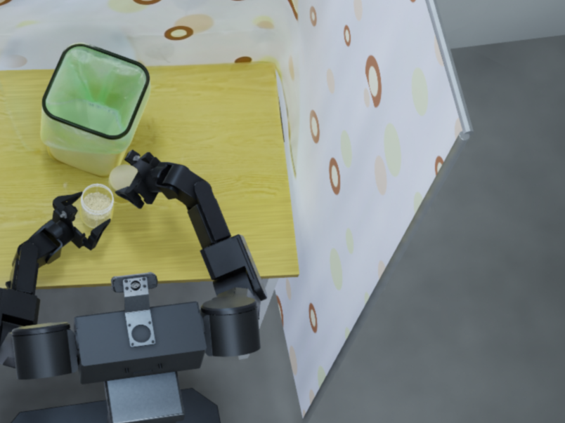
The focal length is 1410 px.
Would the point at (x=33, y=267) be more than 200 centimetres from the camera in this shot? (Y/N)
Y
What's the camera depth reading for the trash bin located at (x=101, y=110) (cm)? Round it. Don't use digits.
three hundred sixty-three centimetres
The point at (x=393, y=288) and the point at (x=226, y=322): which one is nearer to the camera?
the point at (x=226, y=322)
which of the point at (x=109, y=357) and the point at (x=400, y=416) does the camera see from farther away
the point at (x=400, y=416)
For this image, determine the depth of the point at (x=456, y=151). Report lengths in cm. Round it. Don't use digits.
two hundred fifty-eight centimetres
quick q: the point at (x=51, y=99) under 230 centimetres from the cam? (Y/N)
N
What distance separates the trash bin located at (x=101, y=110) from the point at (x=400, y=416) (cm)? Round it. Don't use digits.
one hundred thirty-eight centimetres
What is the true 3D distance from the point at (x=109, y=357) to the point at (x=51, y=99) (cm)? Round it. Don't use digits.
eighty-four centimetres
